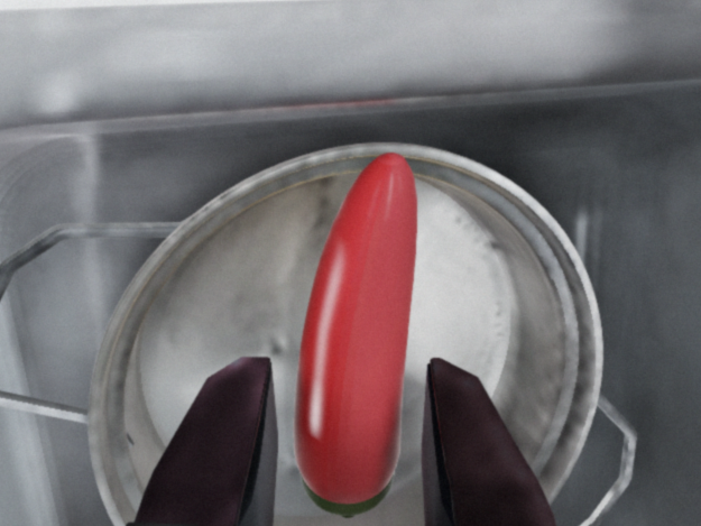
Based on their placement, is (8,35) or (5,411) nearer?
(8,35)

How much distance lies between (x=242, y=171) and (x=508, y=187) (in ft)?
0.173

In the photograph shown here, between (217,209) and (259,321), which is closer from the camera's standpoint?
(217,209)

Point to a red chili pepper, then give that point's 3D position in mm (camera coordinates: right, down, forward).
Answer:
[353, 372], at (1, 19, 115)

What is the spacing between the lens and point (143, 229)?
0.344 feet

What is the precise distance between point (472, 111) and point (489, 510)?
79 mm

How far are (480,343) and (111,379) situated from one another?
0.276 feet

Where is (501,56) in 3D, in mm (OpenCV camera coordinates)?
(21, -29, 90)

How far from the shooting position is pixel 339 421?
0.393ft

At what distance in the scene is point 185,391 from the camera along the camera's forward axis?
0.140m

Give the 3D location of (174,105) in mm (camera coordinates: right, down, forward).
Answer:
(-22, -20, 83)

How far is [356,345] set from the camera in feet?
0.369

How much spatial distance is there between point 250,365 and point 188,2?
64mm

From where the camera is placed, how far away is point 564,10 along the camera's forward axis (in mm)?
91

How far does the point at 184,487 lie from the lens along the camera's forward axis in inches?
3.70

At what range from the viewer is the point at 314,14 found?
8.3 centimetres

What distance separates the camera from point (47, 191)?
0.403 ft
